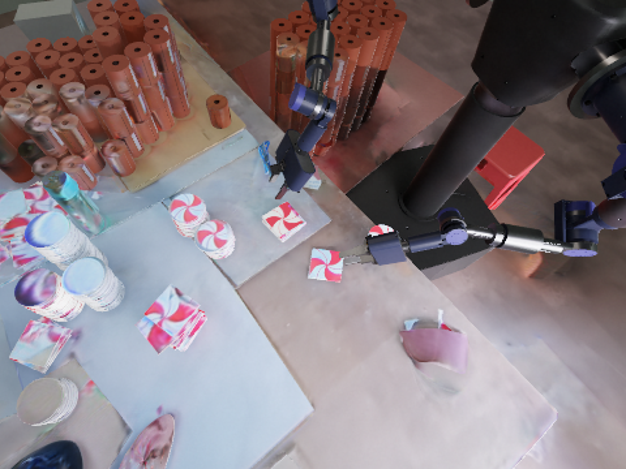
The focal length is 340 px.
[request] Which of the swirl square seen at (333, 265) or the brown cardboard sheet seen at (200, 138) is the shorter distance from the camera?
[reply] swirl square
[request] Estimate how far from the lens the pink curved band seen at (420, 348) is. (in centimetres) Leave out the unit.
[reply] 98.2
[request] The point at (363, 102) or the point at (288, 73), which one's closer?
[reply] point at (288, 73)
